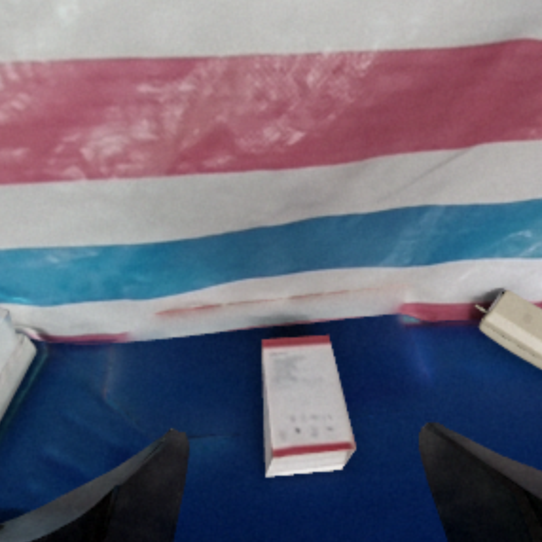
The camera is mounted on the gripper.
Which one's further back, the spot at pixel [518, 14] or the spot at pixel [52, 285]? Return JSON. -> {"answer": "spot at pixel [52, 285]"}
So which is further, the spot at pixel [476, 258] or the spot at pixel [539, 179]? Return JSON. -> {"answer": "spot at pixel [476, 258]"}
What's the distance from my viewpoint to the white box at [302, 414]? I need it in centimeters. Roughly is fine. Return JSON. -> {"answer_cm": 33}
Could you figure out which of the spot at pixel [31, 131] and the spot at pixel [268, 270] is farther away? Return JSON. -> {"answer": "spot at pixel [268, 270]"}
distance camera the spot at pixel [249, 228]
I need it in centimeters. Roughly is fine. Return JSON. -> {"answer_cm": 36}
